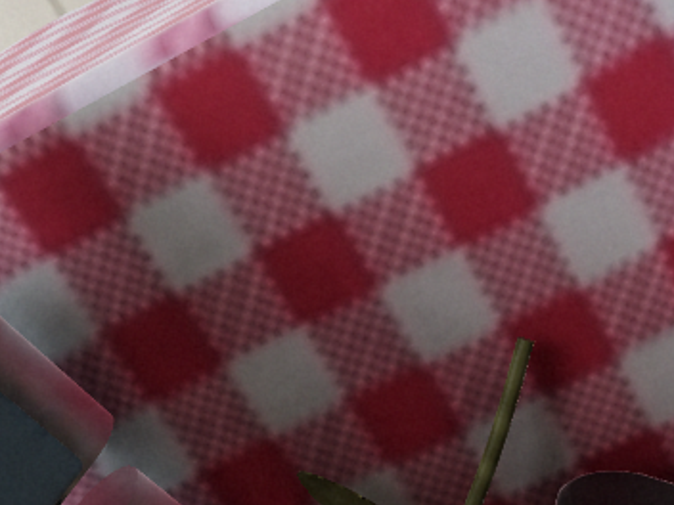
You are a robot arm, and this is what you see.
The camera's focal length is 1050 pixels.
the surface at (355,498) ↔ the surface at (29,132) distance:
58 mm
estimated depth of the surface at (29,132):
120 mm
the surface at (355,498) distance to camera:
129 mm
the surface at (48,111) camera range:
120 mm
camera-to-surface at (207,16) distance:
116 mm
the surface at (655,500) z distance from camera:
121 mm
